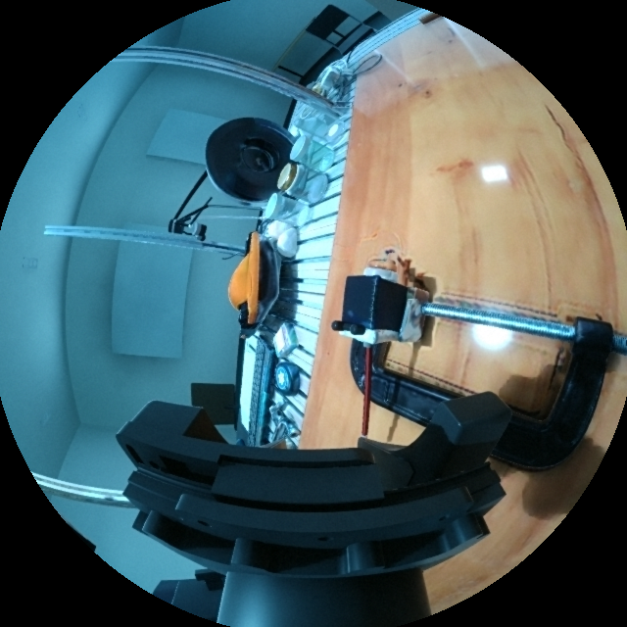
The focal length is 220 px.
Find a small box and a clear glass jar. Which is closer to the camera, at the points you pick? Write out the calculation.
Small box: at (286, 342), depth: about 45.8 cm
Clear glass jar: at (316, 120), depth: about 35.3 cm
Compare the depths: 35.3 < 45.8
Answer: clear glass jar
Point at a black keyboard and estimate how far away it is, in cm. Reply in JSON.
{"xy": [259, 416], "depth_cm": 55.4}
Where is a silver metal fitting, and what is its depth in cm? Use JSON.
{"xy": [278, 417], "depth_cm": 47.3}
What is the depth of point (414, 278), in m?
0.244
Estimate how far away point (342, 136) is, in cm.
39.3
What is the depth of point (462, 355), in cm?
18.7
